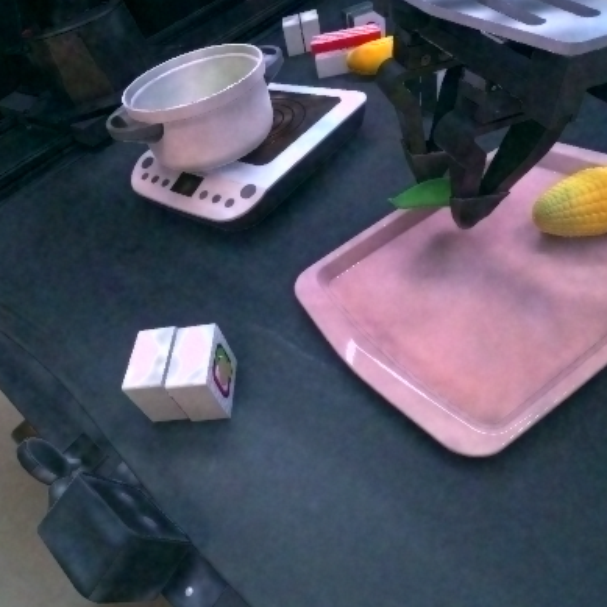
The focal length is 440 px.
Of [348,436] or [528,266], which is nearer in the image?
[348,436]

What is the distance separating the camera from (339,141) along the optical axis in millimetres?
368

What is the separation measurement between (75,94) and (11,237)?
0.206 metres

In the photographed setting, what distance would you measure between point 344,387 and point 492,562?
9.6 cm

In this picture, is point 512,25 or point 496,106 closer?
point 512,25

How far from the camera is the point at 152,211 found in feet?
1.266

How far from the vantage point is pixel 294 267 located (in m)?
0.300

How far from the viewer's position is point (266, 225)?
1.108ft

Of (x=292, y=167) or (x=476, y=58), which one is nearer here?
(x=476, y=58)

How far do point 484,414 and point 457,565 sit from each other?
0.212 ft

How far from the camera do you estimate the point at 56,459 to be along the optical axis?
0.699ft

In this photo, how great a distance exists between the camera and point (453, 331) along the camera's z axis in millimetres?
237

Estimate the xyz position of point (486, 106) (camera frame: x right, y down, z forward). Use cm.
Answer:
(7.2, -7.8, 17.3)

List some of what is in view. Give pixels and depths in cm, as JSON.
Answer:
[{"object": "white block", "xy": [149, 342], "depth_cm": 22.9}, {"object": "green toy corn husk leaf", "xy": [428, 197], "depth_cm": 24.7}, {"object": "white pot", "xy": [206, 113], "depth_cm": 30.3}, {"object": "white toy induction cooker", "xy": [220, 205], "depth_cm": 32.2}]

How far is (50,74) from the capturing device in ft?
1.613

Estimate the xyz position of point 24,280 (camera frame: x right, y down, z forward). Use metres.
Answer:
(-0.233, -0.020, 0.356)

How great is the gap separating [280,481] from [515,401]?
0.378 ft

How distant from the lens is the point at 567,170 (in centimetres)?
30.1
